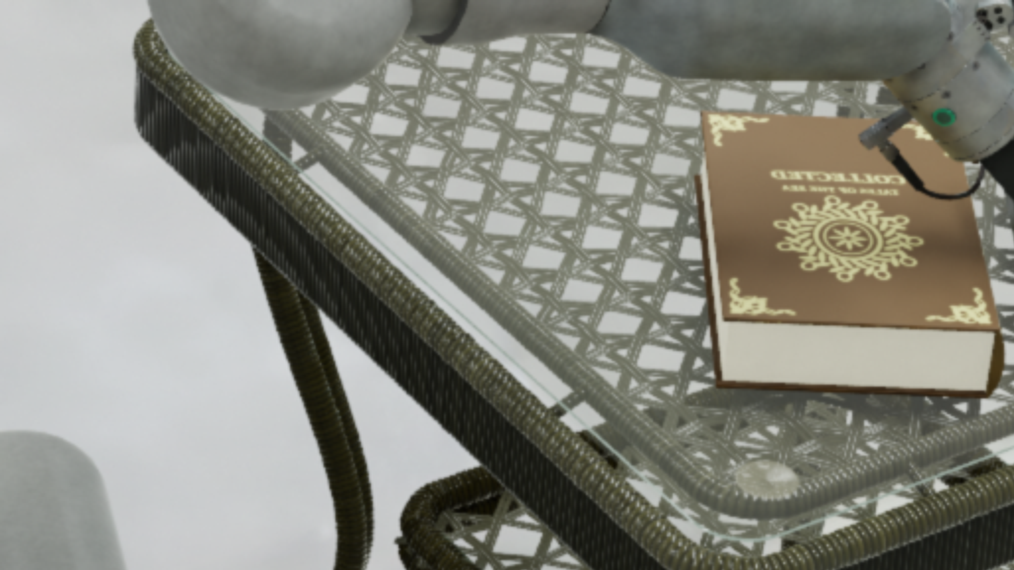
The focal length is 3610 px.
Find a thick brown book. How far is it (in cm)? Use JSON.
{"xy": [880, 306], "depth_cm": 193.3}
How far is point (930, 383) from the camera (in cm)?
194.7
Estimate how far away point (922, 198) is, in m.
2.028
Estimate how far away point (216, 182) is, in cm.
214.3
